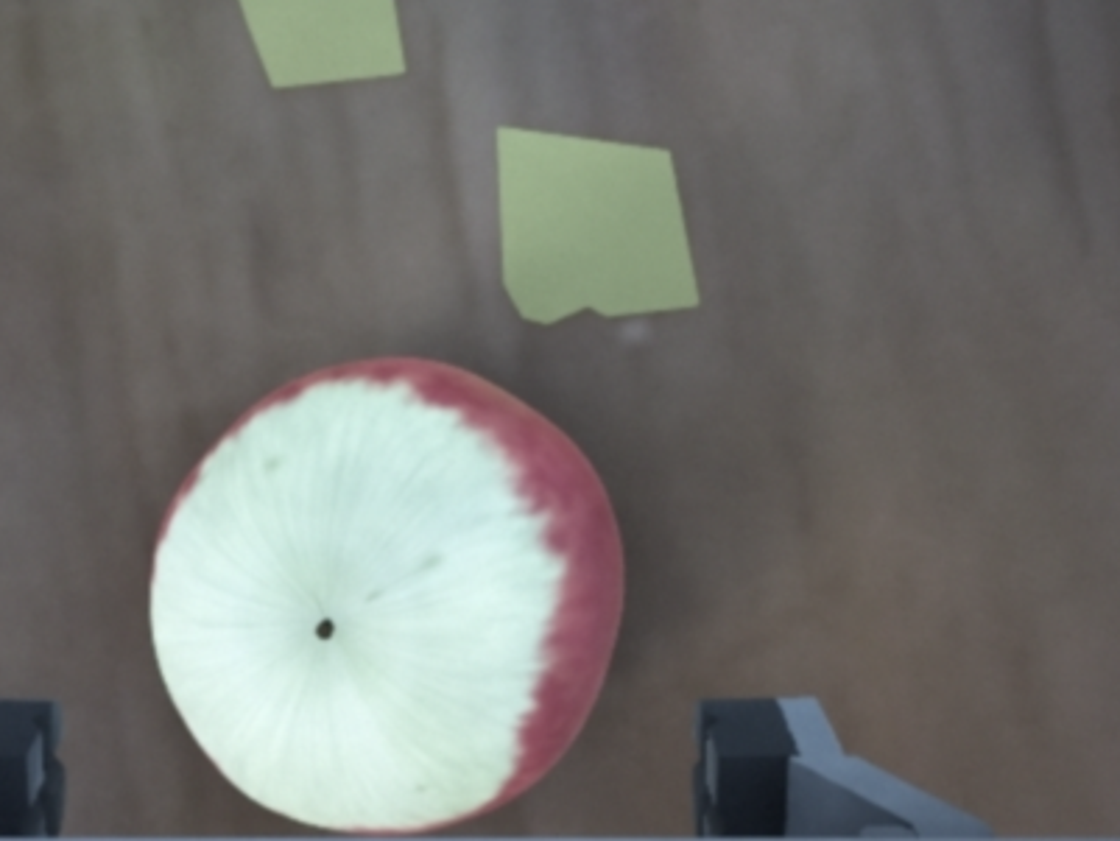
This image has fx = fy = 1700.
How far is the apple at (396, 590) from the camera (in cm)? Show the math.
True span ≈ 7.2 cm
Opposite edges: (219, 768), (558, 429)
Span in pixels = √((558 − 219)² + (768 − 429)²) = 479 px
Depth = focal length × true span / span in pixels = 1700 × 7.2 / 479 = 25.6 cm
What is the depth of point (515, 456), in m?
0.251
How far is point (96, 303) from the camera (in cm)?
31.7
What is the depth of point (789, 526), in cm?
31.0
